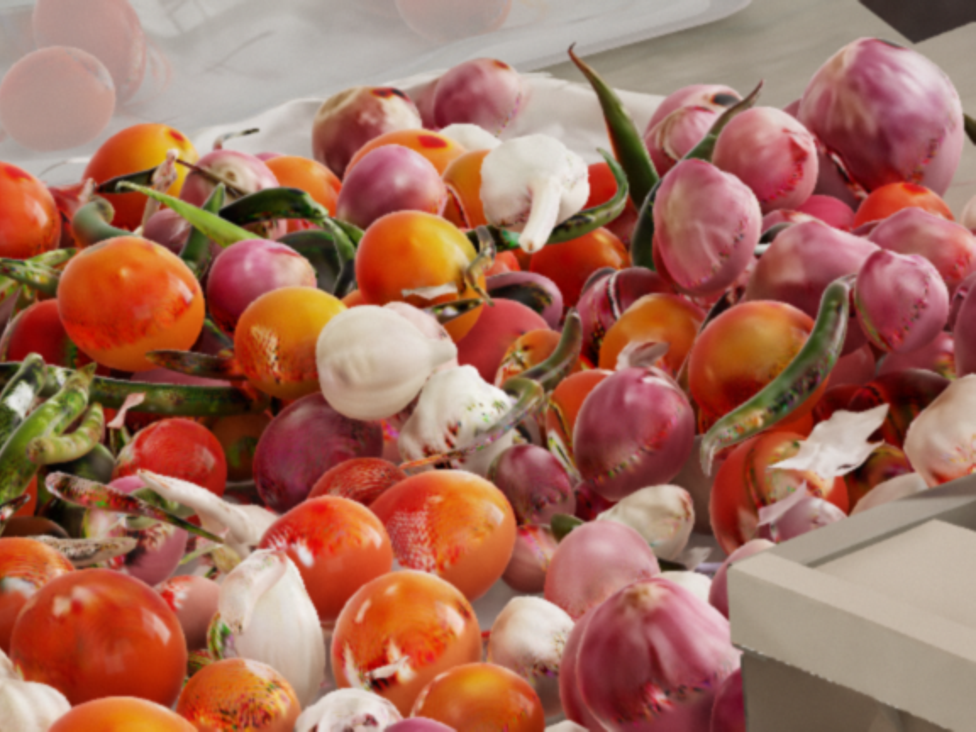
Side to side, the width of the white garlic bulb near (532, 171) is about 0.04 metres.
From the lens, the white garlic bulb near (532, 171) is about 1.57 metres away.
